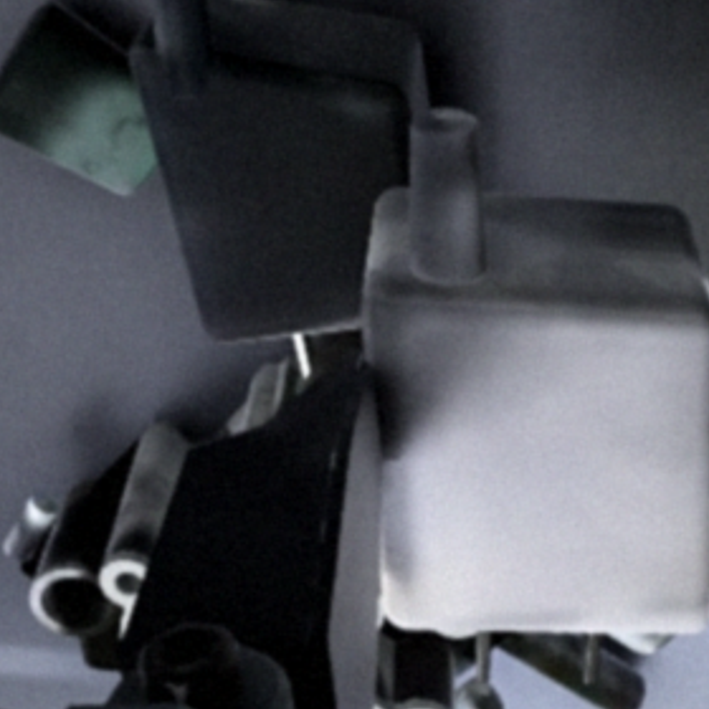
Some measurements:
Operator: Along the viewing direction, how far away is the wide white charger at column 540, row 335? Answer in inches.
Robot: 4.9
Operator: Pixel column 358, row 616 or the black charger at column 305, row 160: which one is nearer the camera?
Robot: pixel column 358, row 616
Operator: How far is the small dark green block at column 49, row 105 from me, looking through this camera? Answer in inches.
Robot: 7.8
